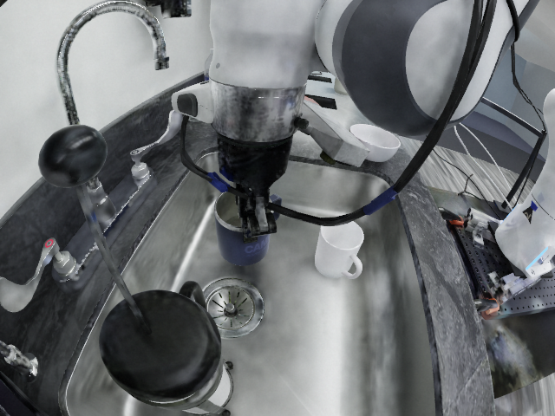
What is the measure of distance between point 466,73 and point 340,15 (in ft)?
0.269

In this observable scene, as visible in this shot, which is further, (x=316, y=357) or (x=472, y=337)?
(x=316, y=357)

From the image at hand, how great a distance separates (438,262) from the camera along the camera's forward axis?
1.014 ft

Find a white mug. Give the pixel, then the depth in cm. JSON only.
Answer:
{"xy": [335, 239], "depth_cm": 48.4}

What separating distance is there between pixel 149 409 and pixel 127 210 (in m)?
0.302

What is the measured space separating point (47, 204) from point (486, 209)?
107.5cm

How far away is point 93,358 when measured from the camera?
0.201 m

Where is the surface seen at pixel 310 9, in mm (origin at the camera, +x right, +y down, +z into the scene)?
(24, -142, 137)

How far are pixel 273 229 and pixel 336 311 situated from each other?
240 millimetres

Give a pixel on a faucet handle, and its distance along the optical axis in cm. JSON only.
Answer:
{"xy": [11, 296], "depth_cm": 12.1}

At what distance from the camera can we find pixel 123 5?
0.573 feet

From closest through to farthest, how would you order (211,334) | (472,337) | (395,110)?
(395,110) < (211,334) < (472,337)

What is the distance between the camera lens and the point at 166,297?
0.172 m

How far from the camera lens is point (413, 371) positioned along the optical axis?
0.819 feet

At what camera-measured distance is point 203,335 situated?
6.09 inches

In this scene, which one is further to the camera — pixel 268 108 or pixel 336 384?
pixel 336 384

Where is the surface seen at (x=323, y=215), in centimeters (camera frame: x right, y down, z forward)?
(10.6, 1.7, 57.3)

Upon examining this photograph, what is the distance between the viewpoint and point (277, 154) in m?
0.228

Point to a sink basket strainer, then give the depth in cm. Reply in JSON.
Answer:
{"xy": [234, 300], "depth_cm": 43.0}

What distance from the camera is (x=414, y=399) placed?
0.218 m
